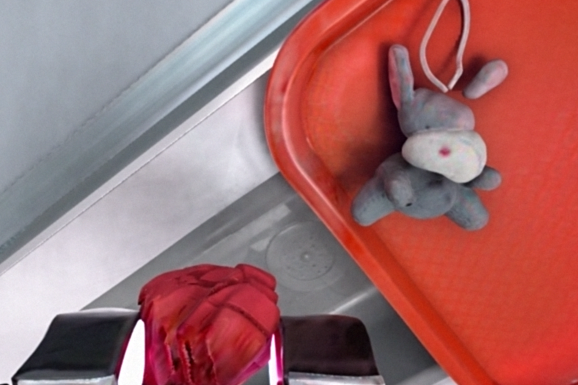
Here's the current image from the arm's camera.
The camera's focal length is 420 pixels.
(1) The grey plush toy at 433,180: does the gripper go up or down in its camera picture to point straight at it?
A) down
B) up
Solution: B
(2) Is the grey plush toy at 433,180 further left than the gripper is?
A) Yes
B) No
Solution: B
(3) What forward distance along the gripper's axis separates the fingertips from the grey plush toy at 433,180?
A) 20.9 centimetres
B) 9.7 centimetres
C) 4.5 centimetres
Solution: C
